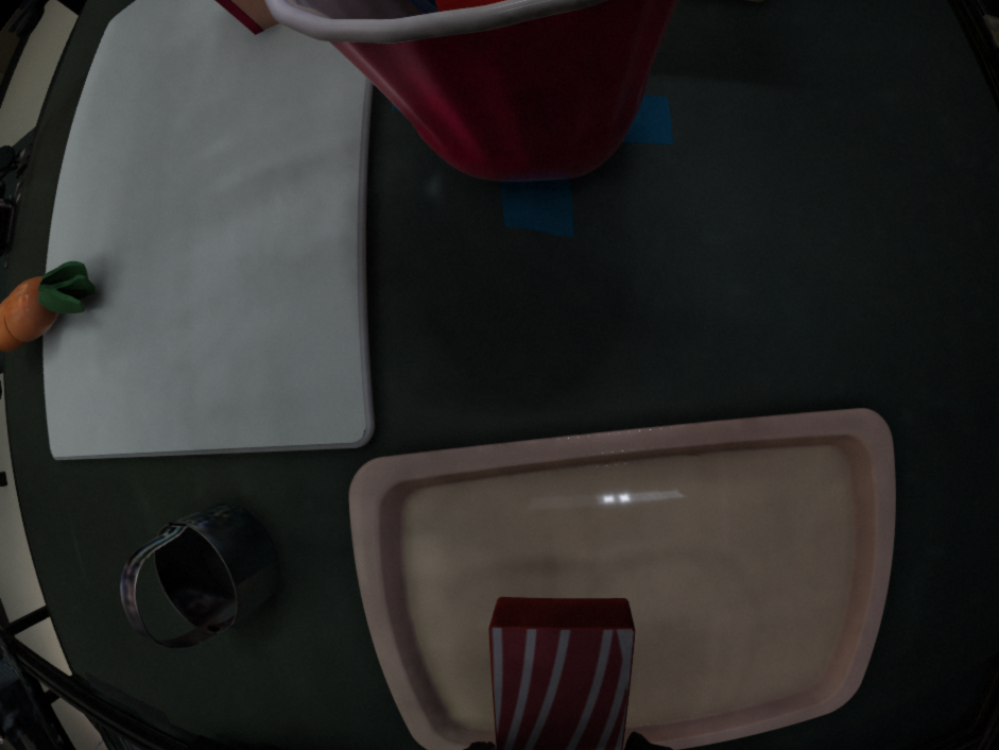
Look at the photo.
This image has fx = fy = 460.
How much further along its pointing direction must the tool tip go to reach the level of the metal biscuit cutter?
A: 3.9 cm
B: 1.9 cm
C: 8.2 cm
C
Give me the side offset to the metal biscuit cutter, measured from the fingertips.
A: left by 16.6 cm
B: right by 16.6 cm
A
